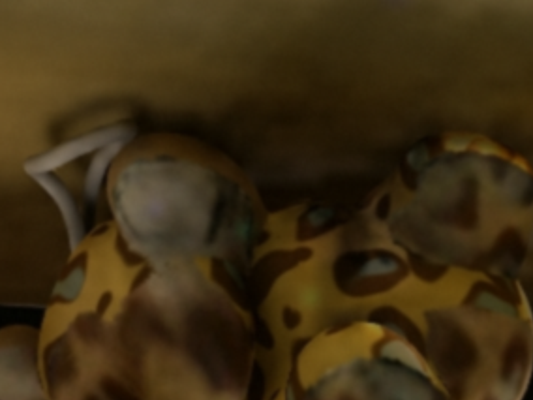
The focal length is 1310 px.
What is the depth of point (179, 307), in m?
0.15
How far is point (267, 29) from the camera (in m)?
0.14
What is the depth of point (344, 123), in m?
0.16
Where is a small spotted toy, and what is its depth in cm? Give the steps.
Position in the image: (306, 318)
Edges: (51, 300), (532, 318)
Size in pixels = √((532 − 51)² + (318 − 300)²) = 481 px
Physical size ≈ 5.7 cm
Distance from the camera = focal length × physical size / size in pixels = 1310 × 5.7 / 481 = 15.5 cm
